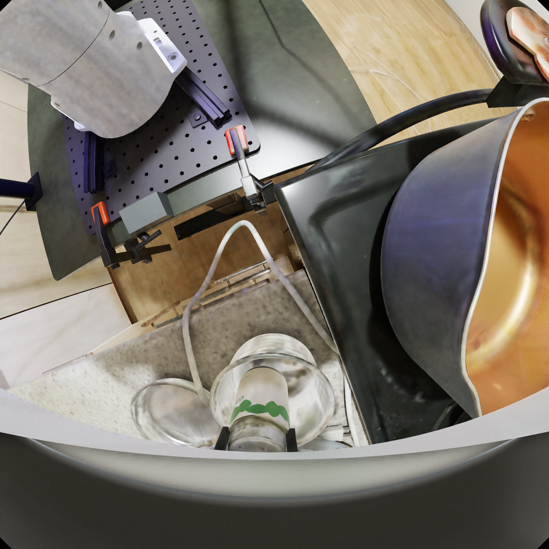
How far does the point at (406,65) lie from the point of view of this shot? 100.9 centimetres
For the log: distance between the point at (143,180) and the point at (420,101)? 144.4 centimetres
Need to know if the point at (425,70) is further from the camera than the point at (375,403). (yes/no) yes
I'd like to know how much farther the point at (420,101) is than the point at (463,402) from where the camera is. 93.8 centimetres
